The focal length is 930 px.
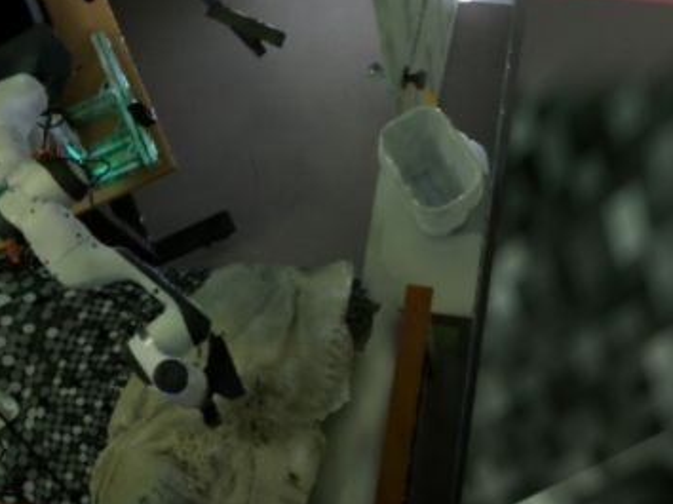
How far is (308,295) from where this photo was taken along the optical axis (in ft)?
7.685

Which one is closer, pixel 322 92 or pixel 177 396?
pixel 177 396

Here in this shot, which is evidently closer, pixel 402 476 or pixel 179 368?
pixel 179 368

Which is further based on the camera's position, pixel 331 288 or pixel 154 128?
pixel 154 128

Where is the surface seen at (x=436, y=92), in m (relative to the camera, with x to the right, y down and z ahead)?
(0.346, -0.553, 3.226)

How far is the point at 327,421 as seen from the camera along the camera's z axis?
7.568 ft

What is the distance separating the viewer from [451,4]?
325.5 centimetres

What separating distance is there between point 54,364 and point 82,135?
2.044ft

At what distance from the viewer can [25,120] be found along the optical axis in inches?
84.10

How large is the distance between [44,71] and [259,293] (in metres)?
0.798

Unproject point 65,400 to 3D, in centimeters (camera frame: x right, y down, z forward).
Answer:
(-66.5, 36.6, 236.3)

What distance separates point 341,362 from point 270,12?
170.5cm

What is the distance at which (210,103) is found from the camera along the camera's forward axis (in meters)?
3.424

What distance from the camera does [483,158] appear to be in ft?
9.789

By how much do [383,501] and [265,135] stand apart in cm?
165.1

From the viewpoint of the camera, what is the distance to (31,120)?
2.166m

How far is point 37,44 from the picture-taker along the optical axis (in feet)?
8.073
